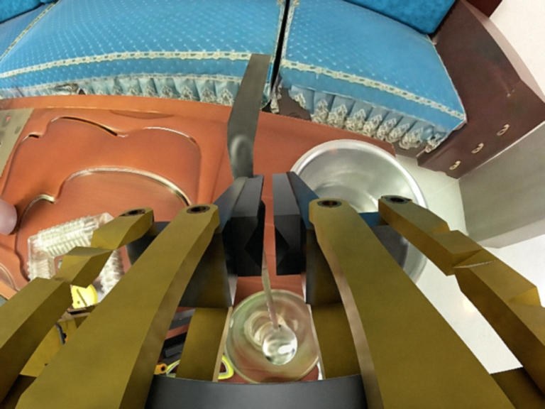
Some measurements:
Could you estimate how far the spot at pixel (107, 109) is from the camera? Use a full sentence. The spot at pixel (107, 109) has a depth from the camera of 14.8 inches.
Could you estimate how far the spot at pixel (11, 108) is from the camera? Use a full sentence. The spot at pixel (11, 108) has a depth from the camera of 13.6 inches.
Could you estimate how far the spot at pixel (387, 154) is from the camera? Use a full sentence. The spot at pixel (387, 154) has a depth from the camera of 13.3 inches.
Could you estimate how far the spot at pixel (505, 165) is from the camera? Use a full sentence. The spot at pixel (505, 165) has a depth from the camera of 31.4 inches.
